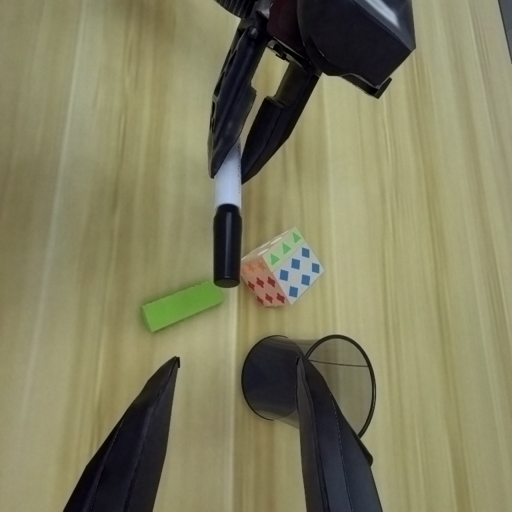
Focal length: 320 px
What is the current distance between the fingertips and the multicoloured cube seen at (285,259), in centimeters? approximately 19.0 centimeters
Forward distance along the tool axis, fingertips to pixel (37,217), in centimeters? approximately 14.9 centimeters
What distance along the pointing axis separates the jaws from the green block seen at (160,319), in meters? approximately 0.114 meters
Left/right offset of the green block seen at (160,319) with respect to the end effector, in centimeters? left 7.4 centimeters
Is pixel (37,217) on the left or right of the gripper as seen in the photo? left
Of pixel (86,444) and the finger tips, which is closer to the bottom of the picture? pixel (86,444)
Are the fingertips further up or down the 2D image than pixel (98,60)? down
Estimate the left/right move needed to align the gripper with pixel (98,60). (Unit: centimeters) left 14.2 centimeters
